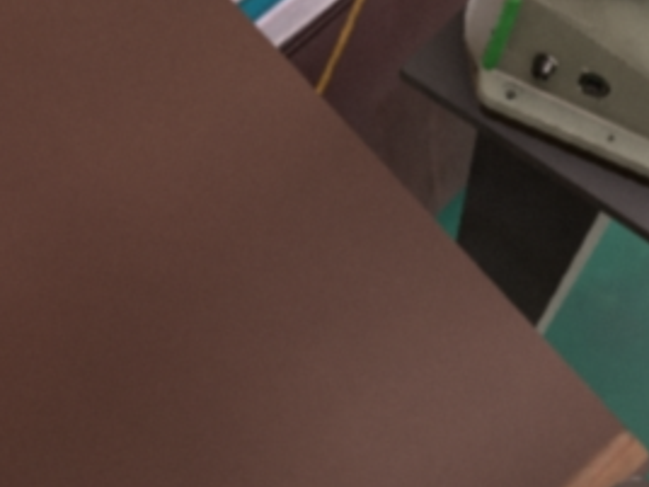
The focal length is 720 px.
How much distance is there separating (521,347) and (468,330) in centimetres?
3.5

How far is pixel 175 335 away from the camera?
466 mm

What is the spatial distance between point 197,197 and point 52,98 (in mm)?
138

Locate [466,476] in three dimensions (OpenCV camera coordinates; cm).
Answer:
(8.4, 13.6, 41.1)

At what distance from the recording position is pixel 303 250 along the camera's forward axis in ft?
1.59

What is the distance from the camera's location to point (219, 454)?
0.43m

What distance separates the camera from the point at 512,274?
78.5cm

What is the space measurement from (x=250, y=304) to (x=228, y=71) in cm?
18.8

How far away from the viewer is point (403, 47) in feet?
3.55

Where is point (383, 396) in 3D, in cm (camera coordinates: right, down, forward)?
(3.9, 9.3, 43.7)

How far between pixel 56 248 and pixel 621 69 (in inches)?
15.10

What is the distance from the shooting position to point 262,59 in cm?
55.7

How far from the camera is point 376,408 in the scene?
1.423 feet

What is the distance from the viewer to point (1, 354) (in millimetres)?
470

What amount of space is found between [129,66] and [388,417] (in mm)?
325

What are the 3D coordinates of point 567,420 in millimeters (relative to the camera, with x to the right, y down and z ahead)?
(149, 108, 419)

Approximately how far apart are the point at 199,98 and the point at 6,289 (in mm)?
181

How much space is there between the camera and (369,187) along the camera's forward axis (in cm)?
50.1
